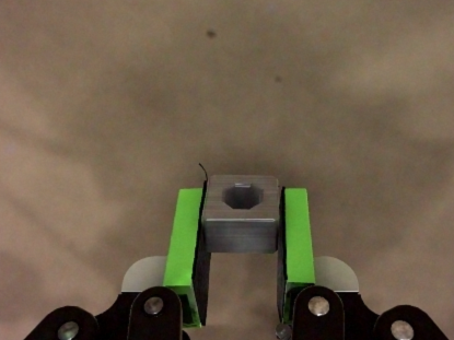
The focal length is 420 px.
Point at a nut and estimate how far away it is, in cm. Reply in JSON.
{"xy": [228, 226], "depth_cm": 11.8}
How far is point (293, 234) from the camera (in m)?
0.118
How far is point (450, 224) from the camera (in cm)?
18.1
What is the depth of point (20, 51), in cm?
13.5
